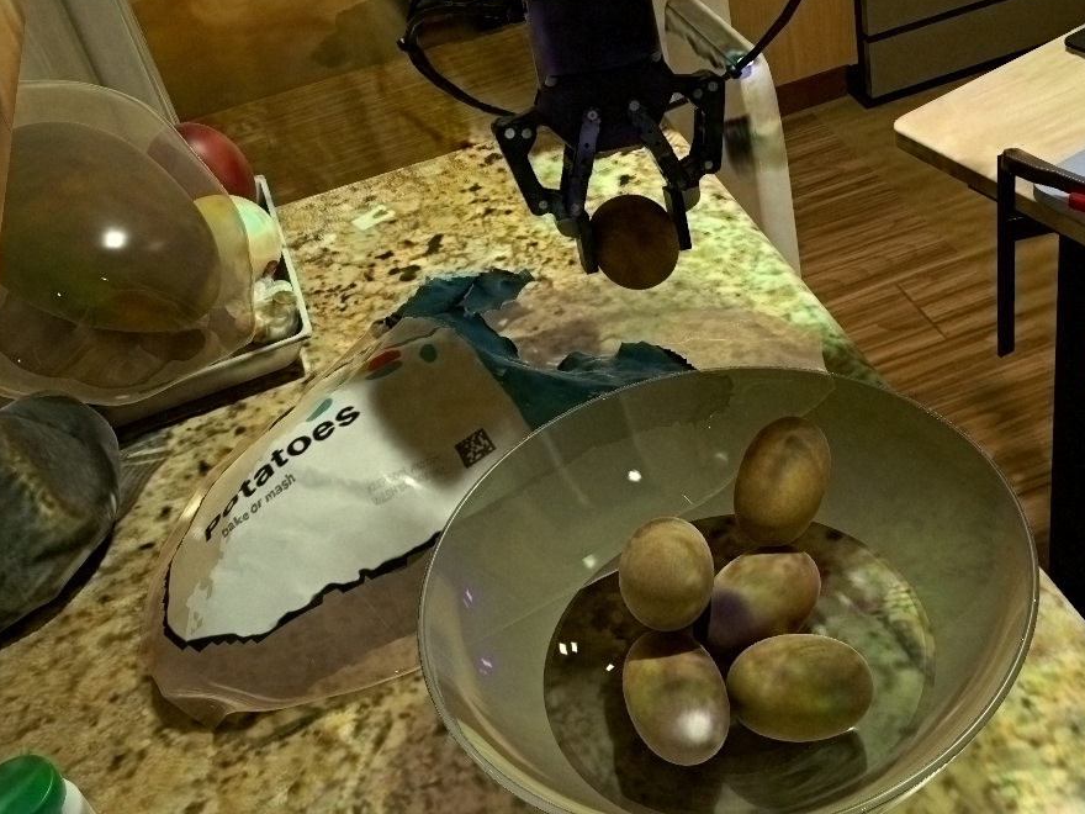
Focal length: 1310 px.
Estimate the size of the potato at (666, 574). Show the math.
Actual span ≈ 6.2 cm
Edges: (666, 517), (666, 631)
Span in the image = 631 - 517 = 114 px
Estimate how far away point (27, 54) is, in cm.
182.7
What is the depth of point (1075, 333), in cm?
130.7
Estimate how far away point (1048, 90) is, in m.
1.263
